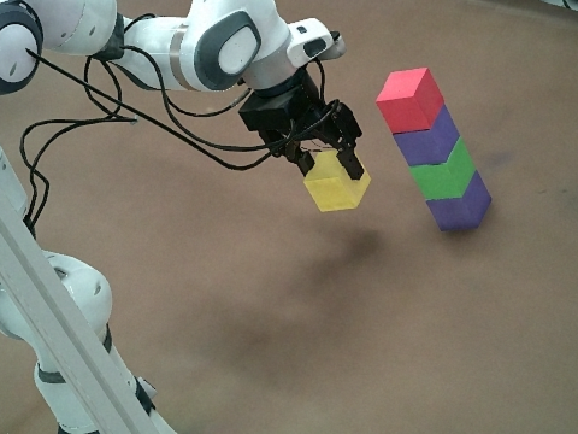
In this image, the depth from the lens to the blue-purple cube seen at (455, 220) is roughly 11.3 ft.
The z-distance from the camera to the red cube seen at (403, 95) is 10.9 ft.
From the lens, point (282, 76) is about 10.9 ft away.
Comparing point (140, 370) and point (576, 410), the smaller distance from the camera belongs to point (576, 410).
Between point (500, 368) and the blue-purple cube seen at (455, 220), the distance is 1.1 ft.
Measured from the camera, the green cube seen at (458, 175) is 11.1 ft away.
